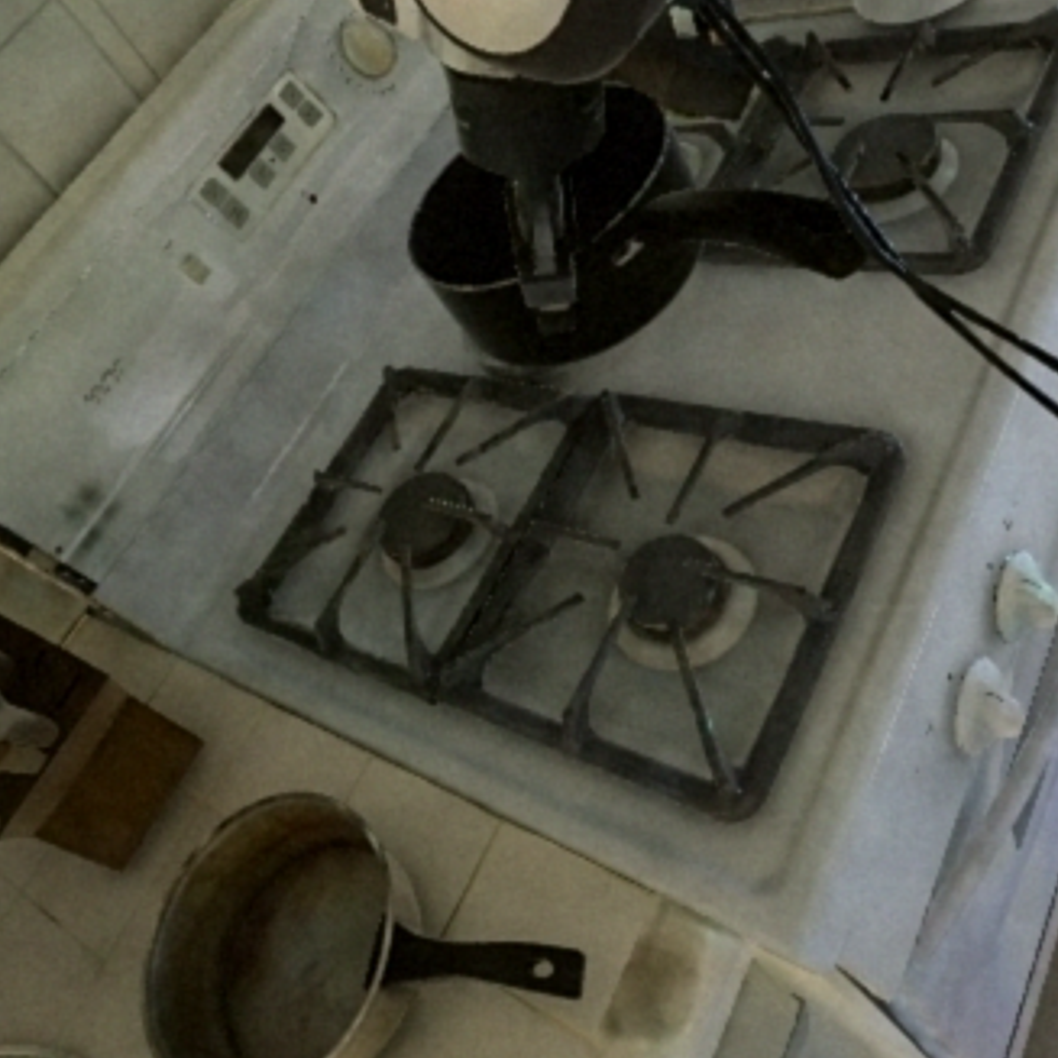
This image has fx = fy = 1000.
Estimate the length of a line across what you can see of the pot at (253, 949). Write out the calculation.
True span ≈ 14.7 cm
Edges: (291, 792), (382, 1044)
Span in pixels = √((382 − 291)² + (1044 − 792)²) = 268 px
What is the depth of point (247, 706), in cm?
72.8
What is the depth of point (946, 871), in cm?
62.6
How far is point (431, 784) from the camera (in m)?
0.63
